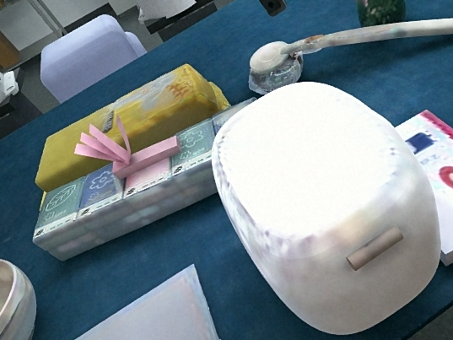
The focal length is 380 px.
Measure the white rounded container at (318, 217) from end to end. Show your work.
Real size ~ 16.5 cm
Edge pixels: (264, 95), (397, 310)
Size in the image = sqrt((397 - 264)**2 + (310 - 95)**2) = 253 px
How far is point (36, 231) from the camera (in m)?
0.40
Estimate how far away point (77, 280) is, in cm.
39.5
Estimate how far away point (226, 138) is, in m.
0.26
